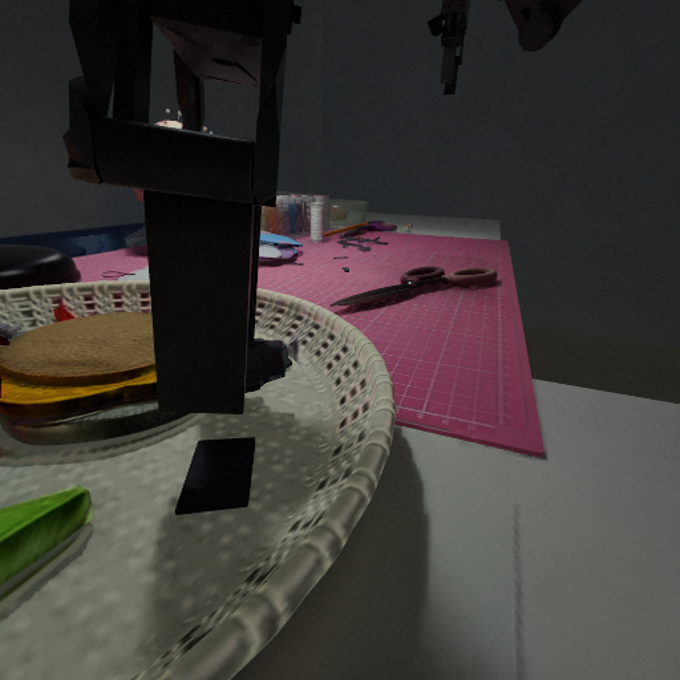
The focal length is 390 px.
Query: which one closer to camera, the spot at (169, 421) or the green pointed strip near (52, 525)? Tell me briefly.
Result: It's the green pointed strip near (52, 525).
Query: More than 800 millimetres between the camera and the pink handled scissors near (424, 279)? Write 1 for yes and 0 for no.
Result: 0
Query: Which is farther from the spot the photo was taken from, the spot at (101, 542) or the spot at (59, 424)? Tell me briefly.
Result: The spot at (59, 424) is further.
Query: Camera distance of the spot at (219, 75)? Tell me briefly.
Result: The spot at (219, 75) sits about 119 millimetres away.
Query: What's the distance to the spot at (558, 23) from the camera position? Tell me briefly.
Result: Roughly 828 millimetres from the viewpoint.
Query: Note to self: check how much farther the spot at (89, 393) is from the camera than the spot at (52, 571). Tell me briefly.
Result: Close to 43 millimetres.
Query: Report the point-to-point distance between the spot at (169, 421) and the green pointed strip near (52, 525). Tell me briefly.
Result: About 51 millimetres apart.
